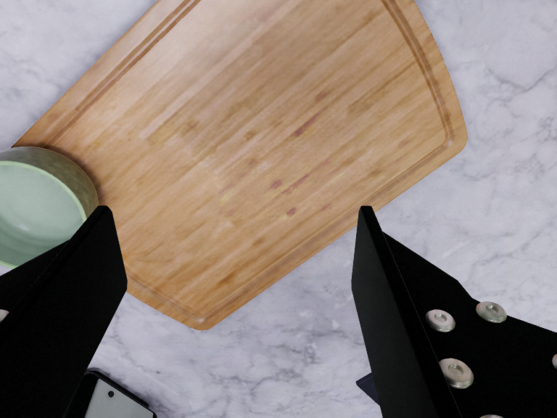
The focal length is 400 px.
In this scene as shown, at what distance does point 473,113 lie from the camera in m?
0.428

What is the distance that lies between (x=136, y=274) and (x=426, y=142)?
35.4cm

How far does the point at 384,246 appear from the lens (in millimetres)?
74

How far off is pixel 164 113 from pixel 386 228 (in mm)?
283

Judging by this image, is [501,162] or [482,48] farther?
[501,162]

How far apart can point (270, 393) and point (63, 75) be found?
497 mm

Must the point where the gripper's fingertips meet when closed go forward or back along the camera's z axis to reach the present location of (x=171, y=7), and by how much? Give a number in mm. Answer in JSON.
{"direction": "forward", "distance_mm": 248}

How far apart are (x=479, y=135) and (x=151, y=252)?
15.11 inches

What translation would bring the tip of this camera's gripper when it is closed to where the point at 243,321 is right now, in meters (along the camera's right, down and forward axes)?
(-0.037, 0.141, 0.437)

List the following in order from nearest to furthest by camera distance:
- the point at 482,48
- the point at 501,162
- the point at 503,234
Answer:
the point at 482,48 < the point at 501,162 < the point at 503,234

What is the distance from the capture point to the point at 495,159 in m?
0.455

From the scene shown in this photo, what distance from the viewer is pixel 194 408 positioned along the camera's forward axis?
604 mm

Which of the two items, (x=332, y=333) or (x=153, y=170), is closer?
(x=153, y=170)

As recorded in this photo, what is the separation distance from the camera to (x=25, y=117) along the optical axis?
1.273 feet

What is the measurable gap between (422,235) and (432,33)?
0.230 metres

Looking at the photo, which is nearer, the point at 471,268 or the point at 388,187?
the point at 388,187

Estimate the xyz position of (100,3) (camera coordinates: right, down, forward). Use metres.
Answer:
(-0.154, -0.178, 0.350)

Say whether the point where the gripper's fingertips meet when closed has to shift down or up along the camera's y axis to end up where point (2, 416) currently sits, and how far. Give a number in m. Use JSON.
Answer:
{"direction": "down", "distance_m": 0.020}

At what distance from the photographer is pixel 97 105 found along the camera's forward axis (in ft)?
1.236

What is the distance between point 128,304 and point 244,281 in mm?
150

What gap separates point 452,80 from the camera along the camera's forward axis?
40.9 centimetres

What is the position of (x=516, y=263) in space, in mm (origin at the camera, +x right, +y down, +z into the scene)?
(312, 72, 530)

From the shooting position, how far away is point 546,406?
5.0 cm

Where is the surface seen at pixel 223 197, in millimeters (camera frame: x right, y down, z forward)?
(-59, -12, 433)

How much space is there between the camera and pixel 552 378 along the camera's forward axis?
53 millimetres

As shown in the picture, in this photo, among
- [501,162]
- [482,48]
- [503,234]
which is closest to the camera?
[482,48]

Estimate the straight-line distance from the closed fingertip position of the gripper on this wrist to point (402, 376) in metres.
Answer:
0.050
